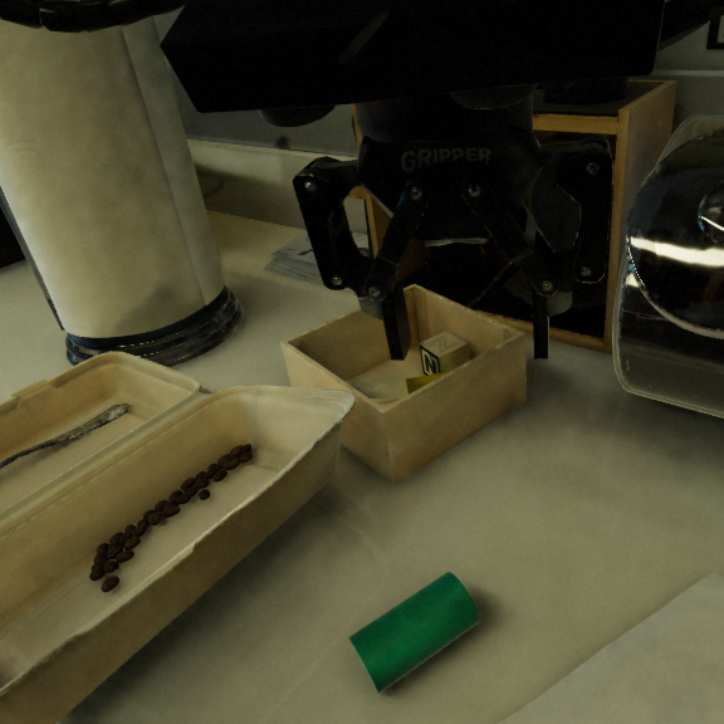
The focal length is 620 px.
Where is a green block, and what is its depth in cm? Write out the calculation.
Location: (416, 642)
Endpoints: (362, 666), (470, 594)
Apparent size = √((470 - 362)² + (666 - 594)²) = 130 px
Physical size ≈ 6.0 cm
Depth = focal length · physical size / apparent size = 620 · 6.0 / 130 = 28.6 cm
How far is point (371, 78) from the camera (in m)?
0.171
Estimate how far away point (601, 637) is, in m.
0.315
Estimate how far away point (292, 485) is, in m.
0.349
